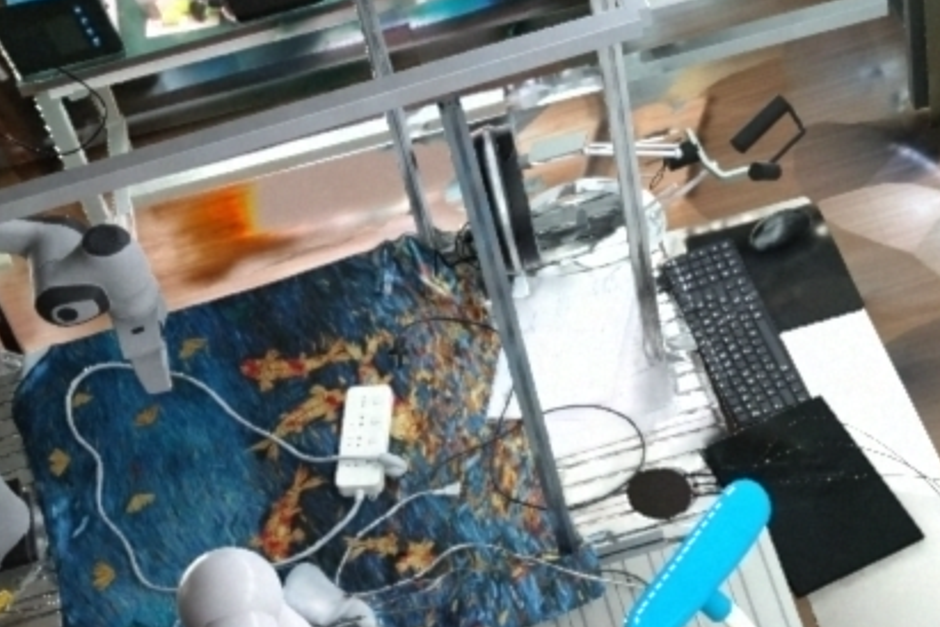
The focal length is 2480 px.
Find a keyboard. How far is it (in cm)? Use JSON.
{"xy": [762, 385], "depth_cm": 394.5}
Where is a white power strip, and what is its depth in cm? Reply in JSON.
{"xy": [364, 417], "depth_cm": 406.4}
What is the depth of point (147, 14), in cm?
486.3
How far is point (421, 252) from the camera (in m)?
4.269
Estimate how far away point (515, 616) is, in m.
3.691
